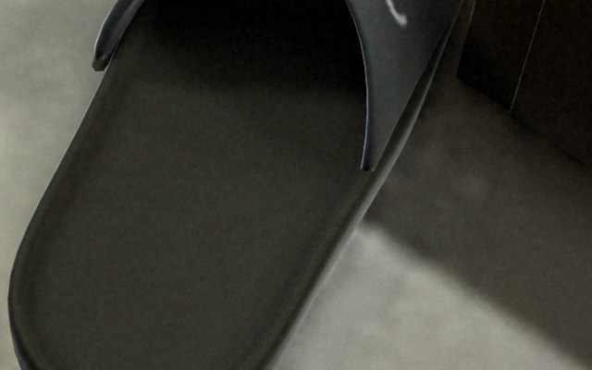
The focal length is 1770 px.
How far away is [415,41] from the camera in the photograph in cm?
55.5

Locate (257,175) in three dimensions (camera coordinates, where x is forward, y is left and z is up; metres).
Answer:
(0.552, 0.012, 0.003)

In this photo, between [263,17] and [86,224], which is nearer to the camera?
[86,224]

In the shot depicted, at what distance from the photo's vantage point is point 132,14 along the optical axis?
56.9 cm

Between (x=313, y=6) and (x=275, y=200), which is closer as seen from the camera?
(x=275, y=200)

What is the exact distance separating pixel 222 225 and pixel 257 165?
0.03 m

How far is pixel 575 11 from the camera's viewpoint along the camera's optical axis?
0.53 meters

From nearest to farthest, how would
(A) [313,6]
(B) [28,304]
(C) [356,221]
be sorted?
(B) [28,304], (C) [356,221], (A) [313,6]

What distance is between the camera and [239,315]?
0.52 m

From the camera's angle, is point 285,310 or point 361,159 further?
point 361,159

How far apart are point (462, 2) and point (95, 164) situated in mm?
138

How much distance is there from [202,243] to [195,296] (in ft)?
0.06

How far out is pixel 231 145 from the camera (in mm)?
557

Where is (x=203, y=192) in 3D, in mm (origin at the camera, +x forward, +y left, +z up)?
(547, 29, -2)

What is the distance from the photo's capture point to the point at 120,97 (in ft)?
1.84

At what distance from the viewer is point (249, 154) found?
0.56 m

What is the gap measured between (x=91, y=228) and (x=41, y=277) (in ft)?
0.07

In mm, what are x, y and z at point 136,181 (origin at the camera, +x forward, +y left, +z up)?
(547, 49, 1)

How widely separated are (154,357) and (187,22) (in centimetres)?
12.2

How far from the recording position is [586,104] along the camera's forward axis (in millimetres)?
562

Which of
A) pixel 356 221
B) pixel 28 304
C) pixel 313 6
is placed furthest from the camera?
pixel 313 6

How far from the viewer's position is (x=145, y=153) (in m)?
0.55

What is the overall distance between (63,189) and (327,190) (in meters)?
0.08
